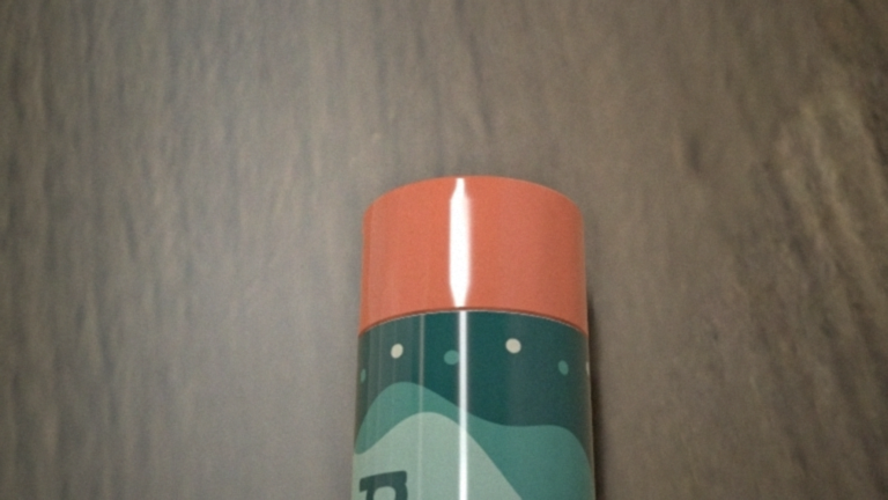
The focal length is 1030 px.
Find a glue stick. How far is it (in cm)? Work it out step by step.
Location: (461, 280)
Edges: (358, 337), (588, 337)
Apparent size = 588 - 358 = 230 px
Real size ≈ 2.6 cm
Distance from the camera = focal length * real size / apparent size = 1030 * 2.6 / 230 = 11.6 cm
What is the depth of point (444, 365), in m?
0.11
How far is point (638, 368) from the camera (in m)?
0.13
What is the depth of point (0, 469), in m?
0.13
